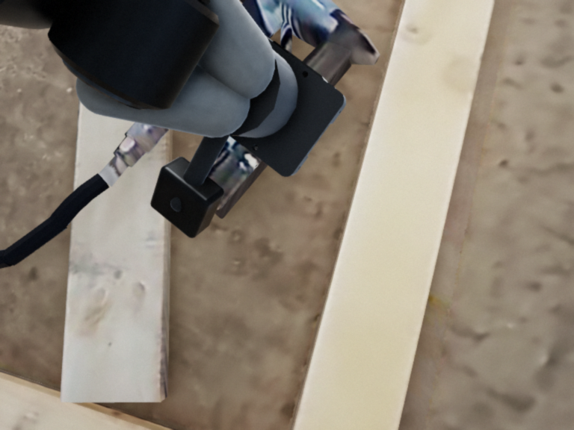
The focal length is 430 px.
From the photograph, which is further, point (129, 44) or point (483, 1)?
point (483, 1)

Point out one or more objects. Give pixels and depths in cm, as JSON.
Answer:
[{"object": "black hose", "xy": [44, 236], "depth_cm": 33.1}]

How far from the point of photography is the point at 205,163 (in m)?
0.278

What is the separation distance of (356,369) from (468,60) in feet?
0.950

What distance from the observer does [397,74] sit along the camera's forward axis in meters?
0.390

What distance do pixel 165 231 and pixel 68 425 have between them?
16.7cm

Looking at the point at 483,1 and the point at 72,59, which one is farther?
the point at 483,1

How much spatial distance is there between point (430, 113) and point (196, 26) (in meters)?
0.263

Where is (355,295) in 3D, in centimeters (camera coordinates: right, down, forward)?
(5.6, 6.5, 35.3)

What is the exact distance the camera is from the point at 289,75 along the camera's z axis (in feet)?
0.847

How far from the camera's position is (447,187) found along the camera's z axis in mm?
370

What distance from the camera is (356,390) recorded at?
33.9 cm

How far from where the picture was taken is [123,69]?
173 mm

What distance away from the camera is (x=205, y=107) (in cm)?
21.5

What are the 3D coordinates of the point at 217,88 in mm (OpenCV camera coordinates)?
(-35, -63, 217)

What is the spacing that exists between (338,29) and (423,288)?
227mm

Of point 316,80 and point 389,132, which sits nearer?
point 316,80

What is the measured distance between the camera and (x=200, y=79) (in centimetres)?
21.3
